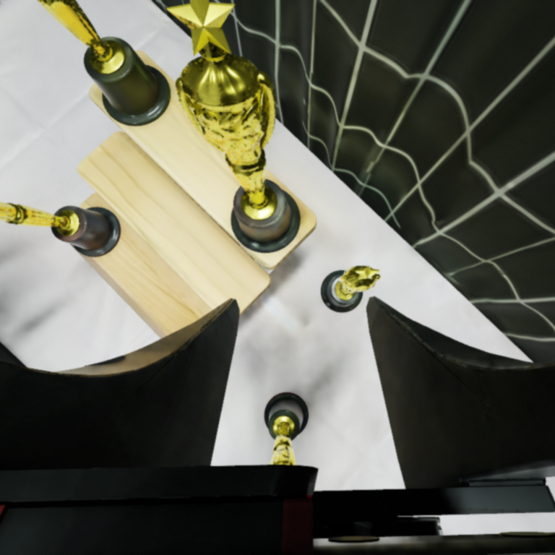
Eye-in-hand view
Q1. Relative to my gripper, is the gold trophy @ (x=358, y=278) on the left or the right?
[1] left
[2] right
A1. 2

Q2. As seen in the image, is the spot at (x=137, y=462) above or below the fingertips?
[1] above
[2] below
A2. 2

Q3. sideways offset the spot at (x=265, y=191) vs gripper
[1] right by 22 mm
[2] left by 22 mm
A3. 2

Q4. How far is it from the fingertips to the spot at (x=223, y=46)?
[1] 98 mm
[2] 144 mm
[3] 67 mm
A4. 1

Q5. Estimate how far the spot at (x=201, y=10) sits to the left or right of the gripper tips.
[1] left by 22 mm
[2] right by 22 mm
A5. 1

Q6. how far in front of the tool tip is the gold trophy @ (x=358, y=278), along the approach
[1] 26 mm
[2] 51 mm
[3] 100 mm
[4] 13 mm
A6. 2

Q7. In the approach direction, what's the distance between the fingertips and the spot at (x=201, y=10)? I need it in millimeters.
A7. 15 mm

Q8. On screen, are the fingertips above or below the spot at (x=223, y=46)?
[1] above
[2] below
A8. 2

